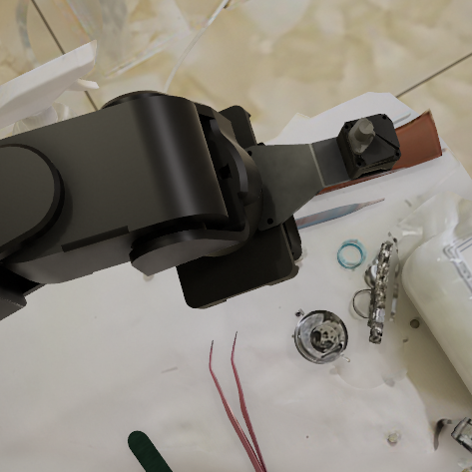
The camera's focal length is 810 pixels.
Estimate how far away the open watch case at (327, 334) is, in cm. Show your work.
True size ~ 3.7 cm
Edge pixels: (292, 337), (348, 333)
Size in pixels = sqrt((348 - 292)**2 + (337 - 333)**2) = 56 px
Distance from the camera = focal length * true size / size in pixels = 810 * 3.7 / 56 = 53.5 cm
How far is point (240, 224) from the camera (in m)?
0.394
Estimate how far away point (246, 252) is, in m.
0.445
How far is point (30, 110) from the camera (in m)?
0.588
